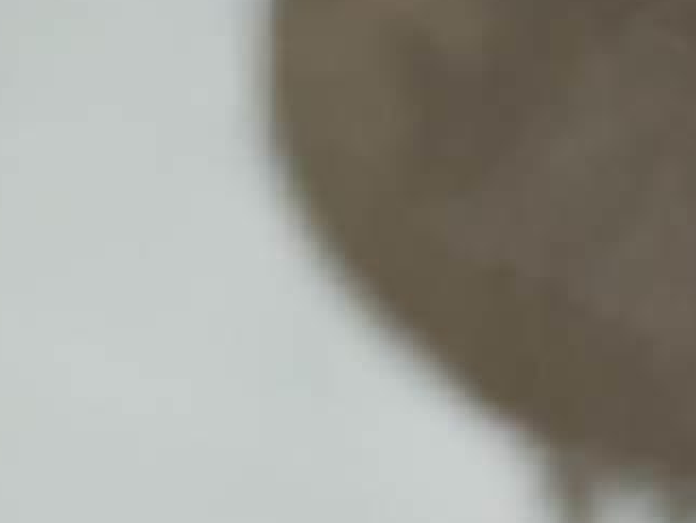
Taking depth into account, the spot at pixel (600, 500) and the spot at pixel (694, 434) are 2.3 cm apart.
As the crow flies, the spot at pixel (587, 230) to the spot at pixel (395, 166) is 4.3 cm.
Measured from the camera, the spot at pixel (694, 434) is 29.0 cm away.
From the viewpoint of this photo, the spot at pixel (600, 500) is 28.6 cm away.
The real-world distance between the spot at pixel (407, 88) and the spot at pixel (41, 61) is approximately 8.3 cm.
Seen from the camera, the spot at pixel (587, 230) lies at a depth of 30.6 cm.
